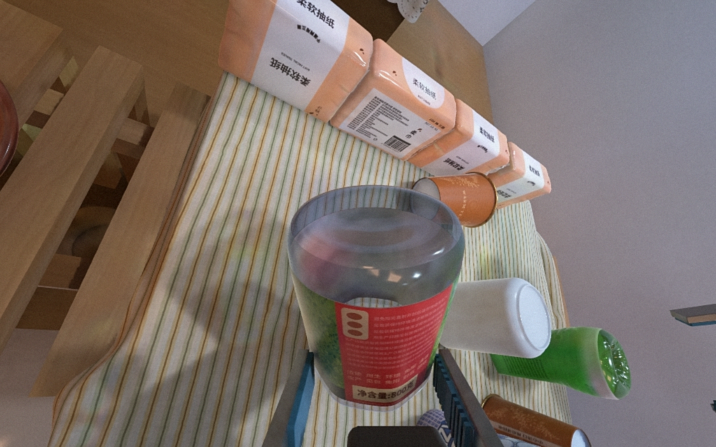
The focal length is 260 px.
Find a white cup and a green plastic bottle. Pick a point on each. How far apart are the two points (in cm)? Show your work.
White cup: pixel (472, 323), depth ≈ 25.3 cm
Green plastic bottle: pixel (605, 375), depth ≈ 24.9 cm
Offset across the image ≈ 13.6 cm
Depth offset = 25.3 - 24.9 = 0.4 cm
Distance = sqrt(offset across the image^2 + depth offset^2) = sqrt(13.6^2 + 0.4^2) = 13.6 cm
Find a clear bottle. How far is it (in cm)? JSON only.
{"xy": [379, 348], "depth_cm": 11.1}
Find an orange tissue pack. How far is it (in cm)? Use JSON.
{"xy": [287, 45], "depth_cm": 20.9}
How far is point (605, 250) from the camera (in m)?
0.84
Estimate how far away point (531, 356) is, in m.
0.23
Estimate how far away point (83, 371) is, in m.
0.16
